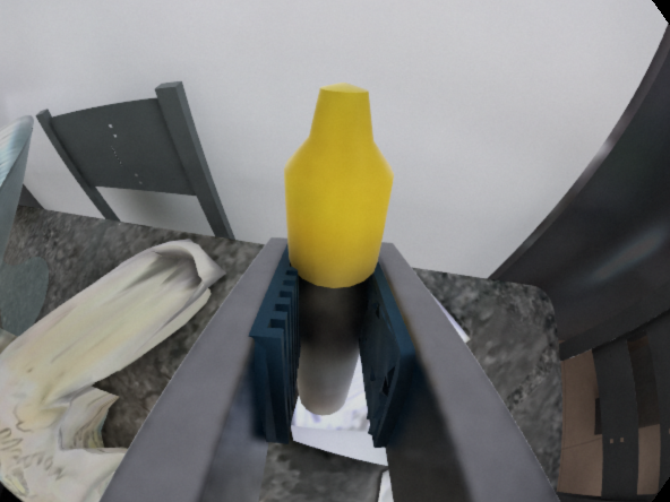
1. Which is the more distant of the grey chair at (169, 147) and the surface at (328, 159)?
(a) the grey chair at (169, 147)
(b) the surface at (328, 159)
(a)
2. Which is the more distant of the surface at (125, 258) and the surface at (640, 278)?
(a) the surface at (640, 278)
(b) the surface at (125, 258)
(a)
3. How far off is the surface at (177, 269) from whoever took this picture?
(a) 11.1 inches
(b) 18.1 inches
(a)
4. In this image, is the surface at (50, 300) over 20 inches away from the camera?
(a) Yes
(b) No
(b)
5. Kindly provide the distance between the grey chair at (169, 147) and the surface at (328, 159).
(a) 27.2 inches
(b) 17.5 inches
(b)
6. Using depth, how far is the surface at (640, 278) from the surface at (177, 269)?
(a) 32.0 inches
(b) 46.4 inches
(b)
